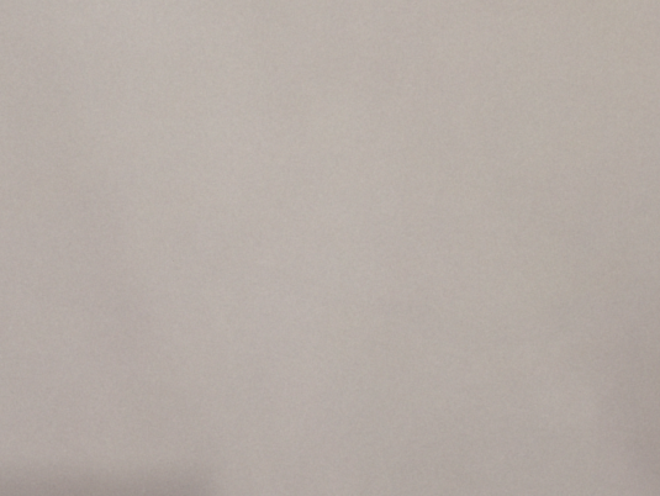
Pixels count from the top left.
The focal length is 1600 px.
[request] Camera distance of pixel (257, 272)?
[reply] 260 millimetres
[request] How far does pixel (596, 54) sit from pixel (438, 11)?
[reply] 29 millimetres
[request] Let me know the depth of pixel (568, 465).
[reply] 241 millimetres
